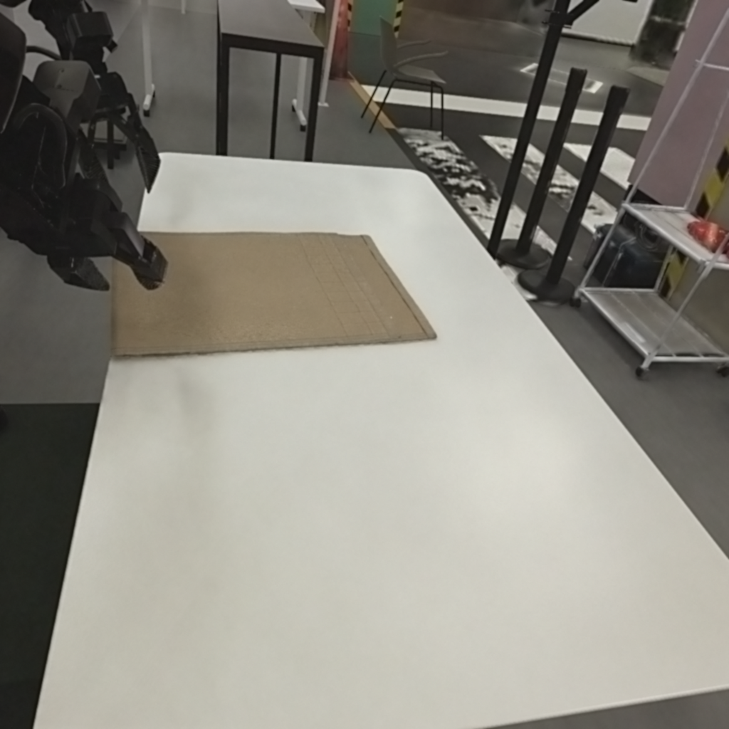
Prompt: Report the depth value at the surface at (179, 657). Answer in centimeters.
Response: around 45.1 cm

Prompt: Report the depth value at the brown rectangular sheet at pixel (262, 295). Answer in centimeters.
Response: around 87.3 cm

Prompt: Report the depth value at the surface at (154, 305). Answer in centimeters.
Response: around 81.4 cm

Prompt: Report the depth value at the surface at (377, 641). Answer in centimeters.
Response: around 48.2 cm

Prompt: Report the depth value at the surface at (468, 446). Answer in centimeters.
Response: around 68.2 cm

